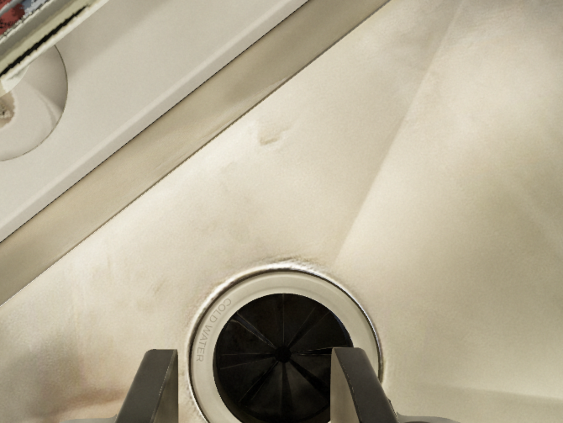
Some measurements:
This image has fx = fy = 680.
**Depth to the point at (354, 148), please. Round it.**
It's roughly 0.41 m from the lens.

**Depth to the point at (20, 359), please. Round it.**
It's roughly 0.40 m from the lens.

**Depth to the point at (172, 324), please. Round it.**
It's roughly 0.41 m from the lens.

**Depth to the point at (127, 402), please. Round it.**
It's roughly 0.11 m from the lens.

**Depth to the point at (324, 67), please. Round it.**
It's roughly 0.40 m from the lens.

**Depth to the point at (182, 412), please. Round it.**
It's roughly 0.41 m from the lens.

